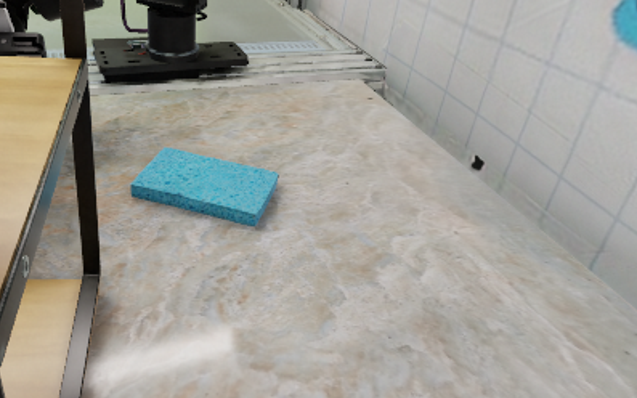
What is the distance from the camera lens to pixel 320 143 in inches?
24.99

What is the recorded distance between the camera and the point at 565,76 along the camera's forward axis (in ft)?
1.91

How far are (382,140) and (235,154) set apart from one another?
0.18m

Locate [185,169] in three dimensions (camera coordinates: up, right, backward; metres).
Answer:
(0.028, -0.129, -0.524)

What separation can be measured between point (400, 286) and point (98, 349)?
0.23 metres

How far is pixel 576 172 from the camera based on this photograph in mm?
586

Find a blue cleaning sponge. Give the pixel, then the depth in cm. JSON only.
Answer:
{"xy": [251, 194], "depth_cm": 50.7}

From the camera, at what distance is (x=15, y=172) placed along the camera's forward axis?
208 mm

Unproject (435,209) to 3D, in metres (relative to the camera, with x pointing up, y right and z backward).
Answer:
(-0.010, 0.111, -0.558)

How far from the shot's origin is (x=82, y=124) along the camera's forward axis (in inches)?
12.82

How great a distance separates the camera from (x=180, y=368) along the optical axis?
0.36m

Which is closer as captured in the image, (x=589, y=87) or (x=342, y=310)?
(x=342, y=310)

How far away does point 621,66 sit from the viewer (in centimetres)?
52.8

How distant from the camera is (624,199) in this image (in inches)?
21.44

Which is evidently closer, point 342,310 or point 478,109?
point 342,310

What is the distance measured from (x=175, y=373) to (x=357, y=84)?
1.762ft
